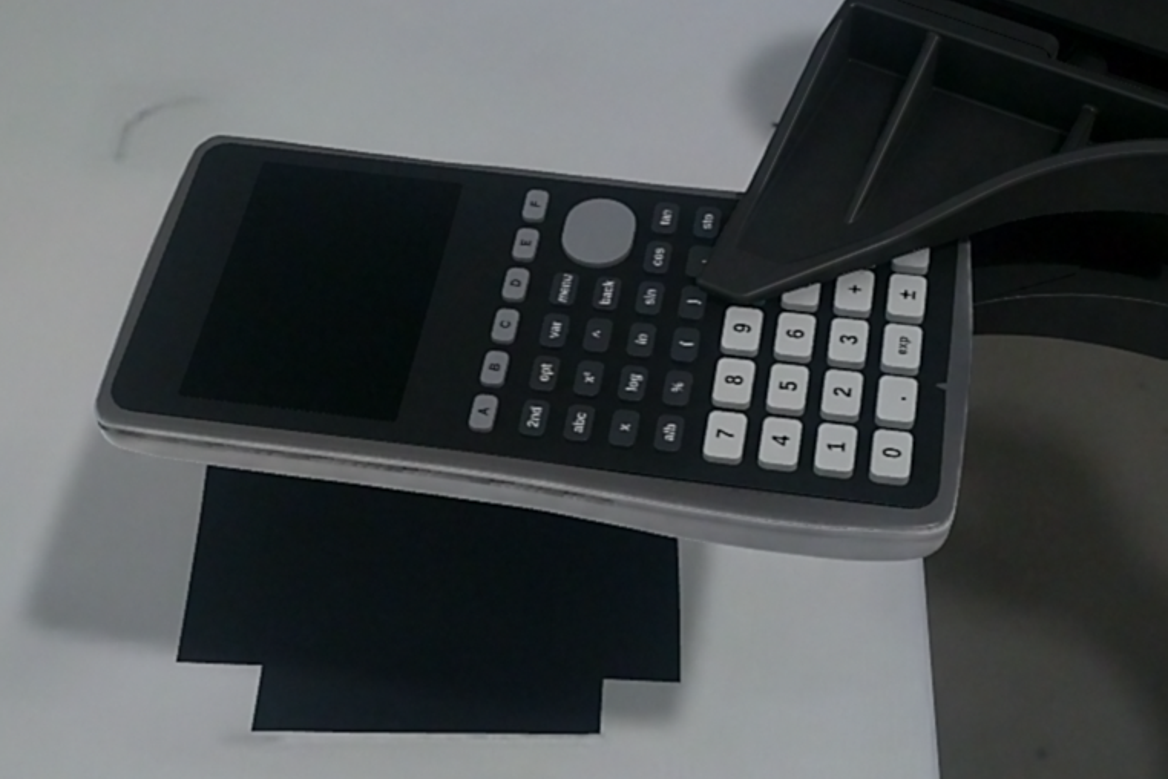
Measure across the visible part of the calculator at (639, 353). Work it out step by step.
True size ~ 18.6 cm
Endpoints: (139, 275), (968, 405)
Apparent size = sqrt((968 - 139)**2 + (405 - 275)**2) = 839 px
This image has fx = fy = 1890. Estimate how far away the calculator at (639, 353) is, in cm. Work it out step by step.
Depth = focal length * true size / apparent size = 1890 * 18.6 / 839 = 41.9 cm
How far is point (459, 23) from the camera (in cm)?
72.7
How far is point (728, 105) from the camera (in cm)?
70.4
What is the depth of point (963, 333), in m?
0.415
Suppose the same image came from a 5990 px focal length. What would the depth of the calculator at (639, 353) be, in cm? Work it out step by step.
Depth = focal length * true size / apparent size = 5990 * 18.6 / 839 = 132.8 cm
